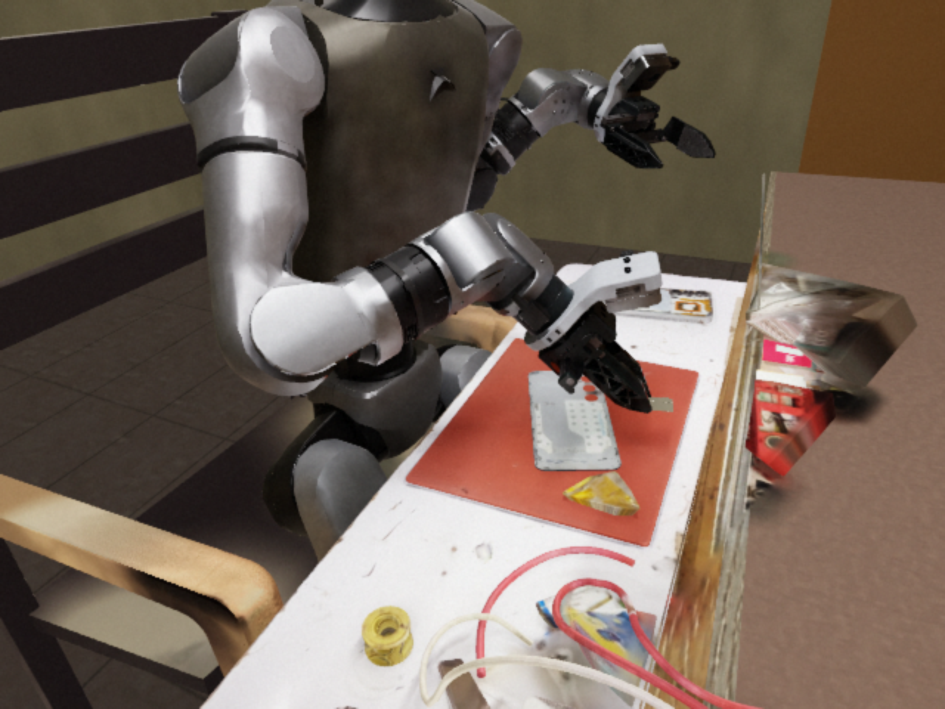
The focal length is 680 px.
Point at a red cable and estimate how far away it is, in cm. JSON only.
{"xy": [490, 601], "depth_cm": 45.2}
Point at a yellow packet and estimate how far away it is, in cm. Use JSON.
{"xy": [586, 494], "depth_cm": 53.4}
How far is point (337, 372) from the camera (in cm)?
72.3
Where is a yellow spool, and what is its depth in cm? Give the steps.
Position in the image: (386, 621)
Edge pixels: (363, 640), (410, 632)
Size in the image = √((410 − 363)² + (640 − 632)²) = 48 px
Real size ≈ 2.9 cm
Distance = focal length × real size ÷ size in the image = 680 × 2.9 ÷ 48 = 41.1 cm
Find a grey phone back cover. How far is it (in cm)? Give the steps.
Position in the image: (567, 430)
Edge pixels: (531, 423), (609, 418)
Size in the image = √((609 − 531)² + (423 − 418)²) = 78 px
Real size ≈ 7.2 cm
Distance = focal length × real size ÷ size in the image = 680 × 7.2 ÷ 78 = 62.8 cm
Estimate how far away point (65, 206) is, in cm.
82.5
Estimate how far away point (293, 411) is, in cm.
125.8
